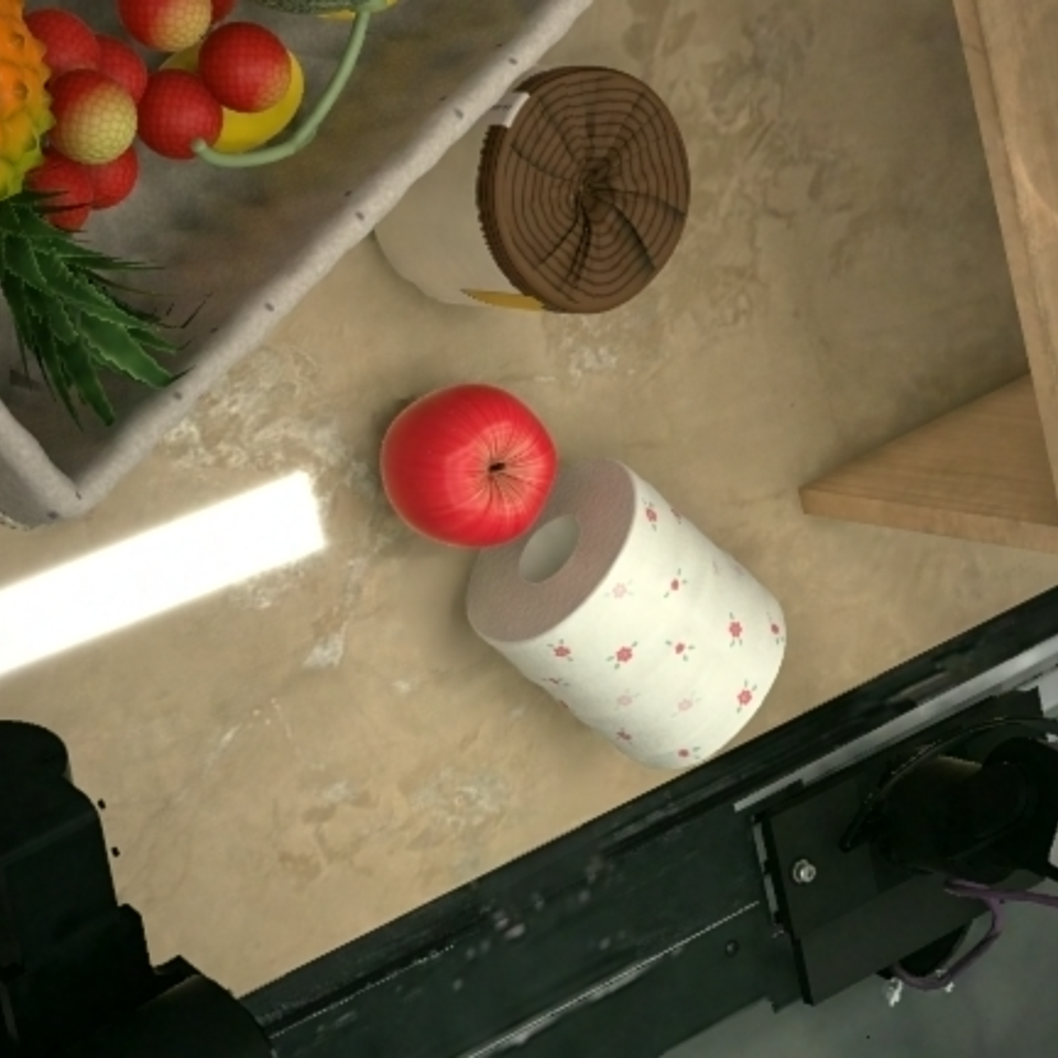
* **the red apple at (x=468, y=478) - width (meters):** 0.08
